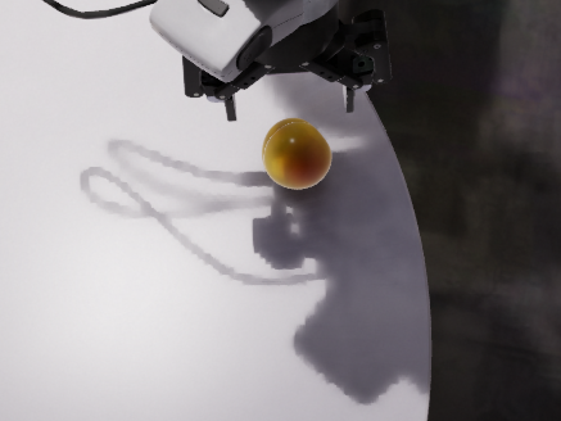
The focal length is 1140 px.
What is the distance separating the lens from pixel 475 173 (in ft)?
5.884

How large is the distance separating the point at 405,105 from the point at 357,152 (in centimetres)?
88.3

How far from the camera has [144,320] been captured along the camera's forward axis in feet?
3.055

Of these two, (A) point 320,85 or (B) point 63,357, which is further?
(A) point 320,85

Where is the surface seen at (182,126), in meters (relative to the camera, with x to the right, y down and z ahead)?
(-0.085, -0.073, 1.003)

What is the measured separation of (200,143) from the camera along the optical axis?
996mm

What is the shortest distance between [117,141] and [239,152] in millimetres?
106

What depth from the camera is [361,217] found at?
961 mm

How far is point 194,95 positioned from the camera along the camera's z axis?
32.55 inches

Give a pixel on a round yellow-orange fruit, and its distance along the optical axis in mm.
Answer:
[308,159], 923 mm

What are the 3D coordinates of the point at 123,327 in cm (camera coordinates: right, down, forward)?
(-12.7, 9.5, 92.9)

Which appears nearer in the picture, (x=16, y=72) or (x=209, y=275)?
(x=209, y=275)

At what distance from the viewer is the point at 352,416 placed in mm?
891

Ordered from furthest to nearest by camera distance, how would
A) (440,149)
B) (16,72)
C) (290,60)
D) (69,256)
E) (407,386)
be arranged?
(440,149) → (16,72) → (69,256) → (407,386) → (290,60)

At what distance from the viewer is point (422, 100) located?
6.077 feet

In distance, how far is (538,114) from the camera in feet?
6.009

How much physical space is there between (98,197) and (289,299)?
18.8 cm

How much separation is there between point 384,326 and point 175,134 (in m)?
0.252
